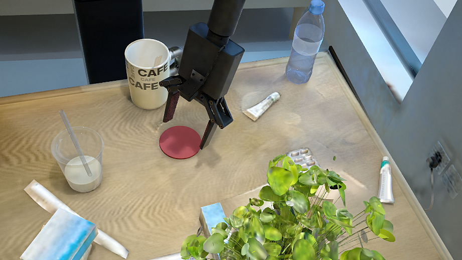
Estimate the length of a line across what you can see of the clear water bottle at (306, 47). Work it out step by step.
Real size ~ 6.1 cm
Edge pixels: (292, 44), (317, 51)
Size in the image = sqrt((317 - 292)**2 + (51 - 44)**2) = 26 px
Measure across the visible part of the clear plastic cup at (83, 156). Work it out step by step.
Real size ~ 8.7 cm
Edge pixels: (61, 170), (103, 144)
Size in the image = sqrt((103 - 61)**2 + (170 - 144)**2) = 49 px
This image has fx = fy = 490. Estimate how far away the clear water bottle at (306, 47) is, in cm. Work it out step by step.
Distance from the camera = focal length * real size / size in the image = 490 * 6.1 / 26 = 115.0 cm
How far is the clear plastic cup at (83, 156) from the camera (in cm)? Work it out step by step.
Distance from the camera = focal length * real size / size in the image = 490 * 8.7 / 49 = 87.0 cm
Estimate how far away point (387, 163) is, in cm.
107.6
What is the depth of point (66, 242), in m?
0.802
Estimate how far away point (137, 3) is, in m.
1.204
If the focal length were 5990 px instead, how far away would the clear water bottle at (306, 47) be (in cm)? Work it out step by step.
Distance from the camera = focal length * real size / size in the image = 5990 * 6.1 / 26 = 1405.3 cm
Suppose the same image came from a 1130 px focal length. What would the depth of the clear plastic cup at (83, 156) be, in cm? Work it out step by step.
Distance from the camera = focal length * real size / size in the image = 1130 * 8.7 / 49 = 200.6 cm
